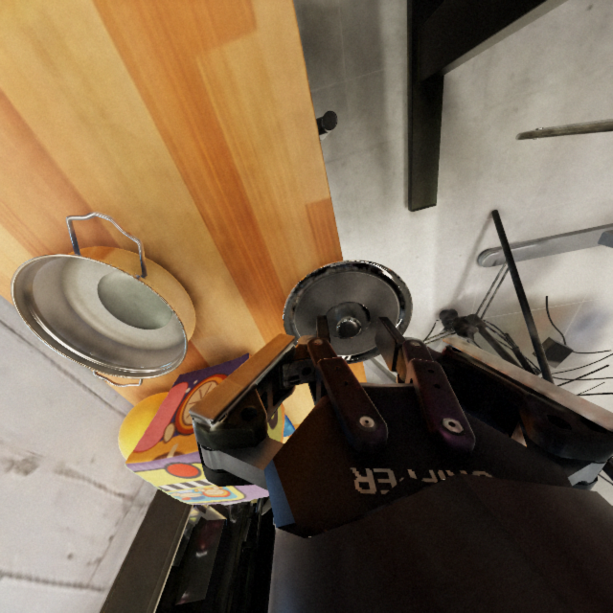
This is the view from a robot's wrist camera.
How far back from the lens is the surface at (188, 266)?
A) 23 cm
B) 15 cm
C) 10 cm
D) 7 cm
B)
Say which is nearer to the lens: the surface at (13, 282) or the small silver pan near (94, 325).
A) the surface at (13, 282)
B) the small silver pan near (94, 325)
A)
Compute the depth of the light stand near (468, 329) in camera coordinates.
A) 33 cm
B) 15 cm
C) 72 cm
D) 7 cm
C)
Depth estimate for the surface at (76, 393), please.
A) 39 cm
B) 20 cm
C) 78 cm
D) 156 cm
B)
